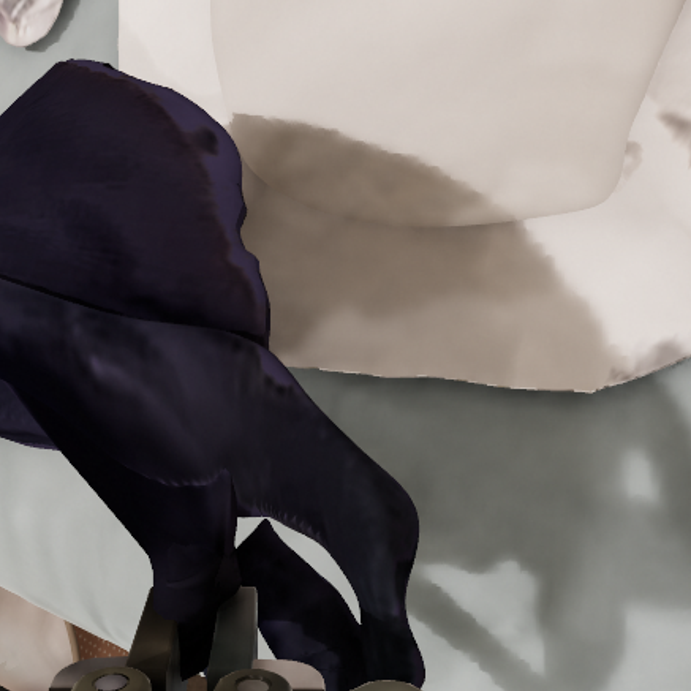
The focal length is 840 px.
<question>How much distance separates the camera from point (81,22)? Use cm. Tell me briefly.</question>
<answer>It's roughly 43.9 centimeters from the lens.</answer>
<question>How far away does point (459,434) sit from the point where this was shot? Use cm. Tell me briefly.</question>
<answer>That's 34.9 centimeters.</answer>
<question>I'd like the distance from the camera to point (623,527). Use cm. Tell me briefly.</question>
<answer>About 33.0 centimeters.</answer>
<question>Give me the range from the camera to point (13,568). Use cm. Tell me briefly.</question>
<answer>Maybe 51.8 centimeters.</answer>
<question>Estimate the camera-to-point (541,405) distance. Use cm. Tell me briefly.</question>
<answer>Roughly 33.4 centimeters from the viewpoint.</answer>
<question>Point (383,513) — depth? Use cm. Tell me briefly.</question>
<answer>Around 15.8 centimeters.</answer>
